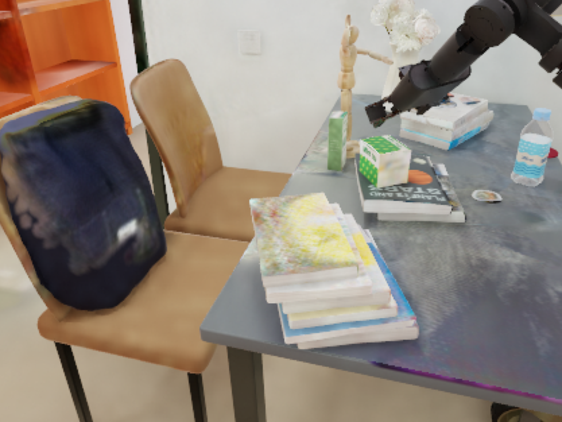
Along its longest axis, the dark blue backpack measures 49 cm.
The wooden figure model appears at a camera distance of 110 cm.
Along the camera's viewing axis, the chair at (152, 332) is 106 cm out.
